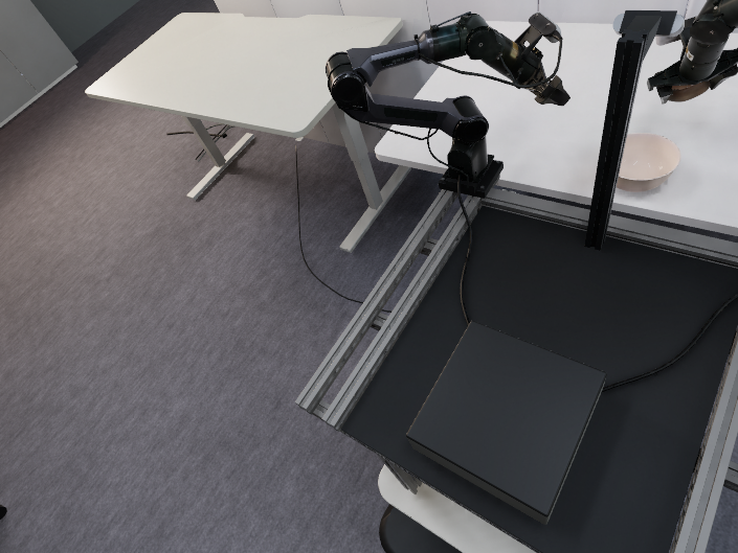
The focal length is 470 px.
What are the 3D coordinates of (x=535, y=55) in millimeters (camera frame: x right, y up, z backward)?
(319, 423, -916)

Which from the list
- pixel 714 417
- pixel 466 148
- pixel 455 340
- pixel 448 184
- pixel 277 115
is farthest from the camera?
pixel 277 115

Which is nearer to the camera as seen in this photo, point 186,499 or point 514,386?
point 514,386

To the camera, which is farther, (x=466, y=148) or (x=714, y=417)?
(x=466, y=148)

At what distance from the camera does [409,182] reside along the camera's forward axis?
2.360m

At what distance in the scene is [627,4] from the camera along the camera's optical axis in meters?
1.377

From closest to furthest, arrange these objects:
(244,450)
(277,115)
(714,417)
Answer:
(714,417), (277,115), (244,450)

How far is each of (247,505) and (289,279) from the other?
3.177ft

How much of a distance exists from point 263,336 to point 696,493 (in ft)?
5.399

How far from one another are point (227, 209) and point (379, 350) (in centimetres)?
195.3

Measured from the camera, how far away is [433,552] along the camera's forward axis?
3.995 ft

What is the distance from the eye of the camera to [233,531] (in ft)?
5.150

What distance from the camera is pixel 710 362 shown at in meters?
0.775

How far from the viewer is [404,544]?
1.245m

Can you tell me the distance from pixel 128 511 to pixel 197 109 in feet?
5.050

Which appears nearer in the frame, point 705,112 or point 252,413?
point 705,112

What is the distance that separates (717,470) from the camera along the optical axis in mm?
666

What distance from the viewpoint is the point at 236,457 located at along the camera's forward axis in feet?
5.663

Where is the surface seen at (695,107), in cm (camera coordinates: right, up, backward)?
(78.0, 40.5, -115.2)

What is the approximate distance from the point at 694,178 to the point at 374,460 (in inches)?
47.93

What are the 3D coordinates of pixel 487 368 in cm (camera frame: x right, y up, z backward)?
(19.7, -15.4, -78.9)

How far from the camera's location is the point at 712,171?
1030 millimetres

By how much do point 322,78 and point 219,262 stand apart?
1110mm
